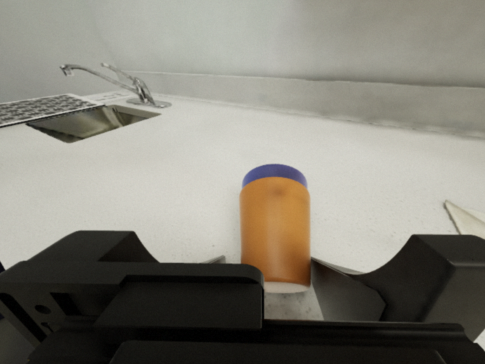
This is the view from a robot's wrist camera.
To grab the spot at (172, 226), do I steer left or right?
For the spot at (172, 226), it's left.
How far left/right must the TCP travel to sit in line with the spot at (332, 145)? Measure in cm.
Something like 15.2 centimeters to the right.
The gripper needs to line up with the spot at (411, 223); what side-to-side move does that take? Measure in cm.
It comes to 17.8 centimeters to the right.
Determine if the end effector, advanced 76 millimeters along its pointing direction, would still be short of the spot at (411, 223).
No
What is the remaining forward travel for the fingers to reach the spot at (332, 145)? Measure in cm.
Around 25.6 centimeters forward.
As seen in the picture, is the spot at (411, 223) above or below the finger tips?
The spot at (411, 223) appears above the finger tips in the picture.
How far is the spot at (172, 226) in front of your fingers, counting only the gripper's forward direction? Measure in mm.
The spot at (172, 226) is 50 millimeters ahead.
